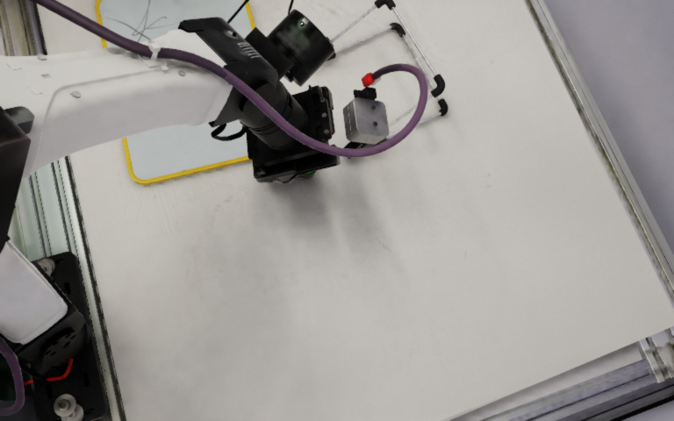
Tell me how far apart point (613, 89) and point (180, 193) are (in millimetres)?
619

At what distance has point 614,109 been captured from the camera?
32.35 inches

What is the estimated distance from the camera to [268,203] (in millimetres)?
753

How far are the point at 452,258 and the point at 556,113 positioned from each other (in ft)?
0.901

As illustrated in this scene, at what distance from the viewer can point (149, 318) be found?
696 mm

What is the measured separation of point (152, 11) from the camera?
820mm

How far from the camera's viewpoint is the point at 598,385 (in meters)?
0.728

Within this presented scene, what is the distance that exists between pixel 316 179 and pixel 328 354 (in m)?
0.229

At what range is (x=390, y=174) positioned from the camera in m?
0.779

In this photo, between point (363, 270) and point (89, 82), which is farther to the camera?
point (363, 270)

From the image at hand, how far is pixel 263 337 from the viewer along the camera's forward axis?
27.56 inches

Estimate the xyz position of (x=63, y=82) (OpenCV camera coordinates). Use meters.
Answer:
(-0.162, -0.076, 0.340)

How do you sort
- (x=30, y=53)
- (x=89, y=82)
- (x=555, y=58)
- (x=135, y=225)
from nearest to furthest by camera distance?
(x=89, y=82)
(x=135, y=225)
(x=30, y=53)
(x=555, y=58)

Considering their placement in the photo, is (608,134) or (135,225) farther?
(608,134)

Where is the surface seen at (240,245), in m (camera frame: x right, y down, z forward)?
(-0.123, 0.044, 0.733)

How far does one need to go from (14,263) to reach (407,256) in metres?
0.462

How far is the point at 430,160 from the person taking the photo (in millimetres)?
790

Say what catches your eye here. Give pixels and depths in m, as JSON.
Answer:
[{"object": "whiteboard easel stand", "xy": [443, 109], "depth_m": 0.803}]
